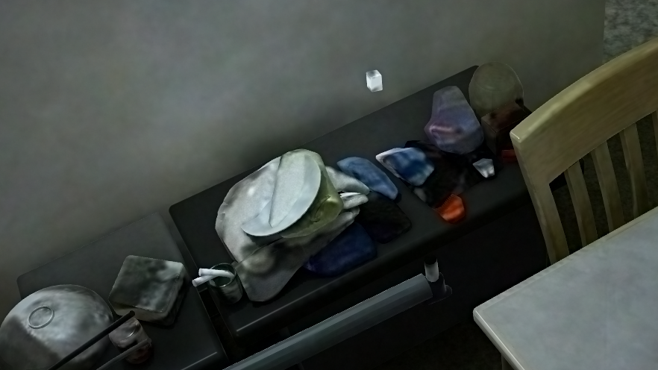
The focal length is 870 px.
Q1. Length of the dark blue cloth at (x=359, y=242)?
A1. Approx. 0.12m

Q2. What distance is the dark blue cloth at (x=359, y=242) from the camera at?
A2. Approx. 1.69m

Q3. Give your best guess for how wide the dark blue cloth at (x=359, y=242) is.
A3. Approx. 0.07m

